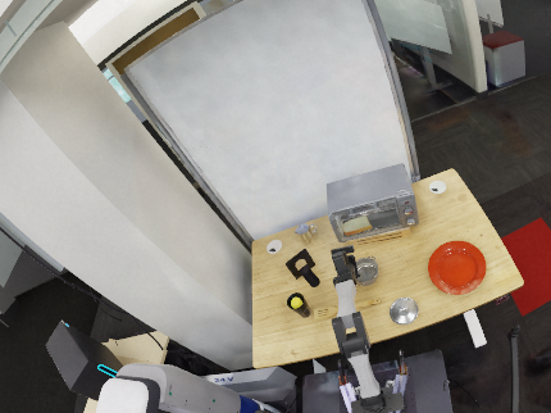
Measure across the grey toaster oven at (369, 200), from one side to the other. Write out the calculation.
Physical size ≈ 28.2 cm
Edges: (363, 173), (377, 233)
Apparent size = √((377 − 363)² + (233 − 173)²) = 62 px
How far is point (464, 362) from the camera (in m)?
1.439
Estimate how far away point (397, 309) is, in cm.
111.2
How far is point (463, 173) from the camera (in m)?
2.324
